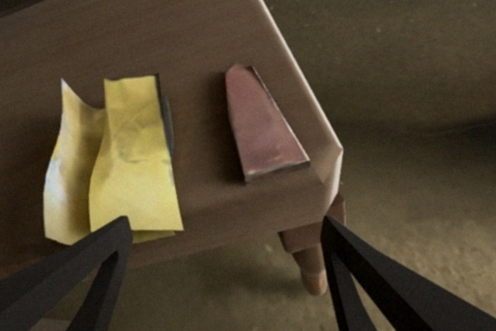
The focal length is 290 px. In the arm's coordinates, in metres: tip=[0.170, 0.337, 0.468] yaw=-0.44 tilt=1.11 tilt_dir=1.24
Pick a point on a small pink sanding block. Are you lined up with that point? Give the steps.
Small pink sanding block: pixel (258, 108)
Going straight down, the gripper lands at: (295, 317)
Gap right in the image ≈ 0.013 m, ignoring height (the point only appears left of the landing spot because of the viewpoint)
Gap up in the image ≈ 0.086 m
Image right, in the arm's axes = (cos(yaw), sin(yaw)) = (cos(-0.44), sin(-0.44)) = (0.905, -0.426)
Image up, in the arm's axes = (-sin(yaw), cos(yaw)) = (0.426, 0.905)
Move = gap right * image right + gap up * image up = 0.013 * (0.905, -0.426) + 0.086 * (0.426, 0.905) = (0.048, 0.072) m
Target = tip + move = (0.170, 0.337) + (0.048, 0.072) = (0.218, 0.409) m
Length of the move = sqrt(0.048^2 + 0.072^2) = 0.087 m
Lined up (within 0.02 m)? 0.087 >= 0.02, so no
